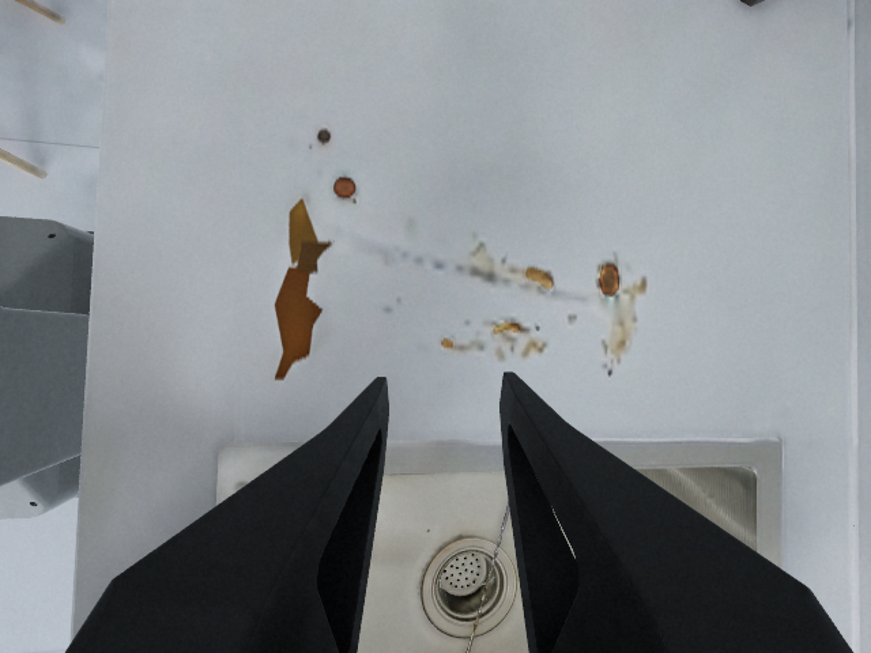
Prompt: distance gripper fingertips→the point at (636,441)? Tell me briefly.
Response: Around 24.8 cm to the point at (636,441).

Prompt: Must the jaws be moved left so they line up with the point at (407,606)? (yes/no)
Response: Yes.

Prompt: How much does the wrist need to advance for the fingertips to be even with the point at (407,606)? Tell me briefly.
Response: Still 10.7 cm.

Prompt: If the gripper moves 20 cm in the direction it points, is it still short of the point at (769,551), or not? (yes/no)
Response: No.

Prompt: Lateral shift needed to align the end effector with the point at (769,551)? Tell me briefly.
Response: Looks like 26.3 cm right.

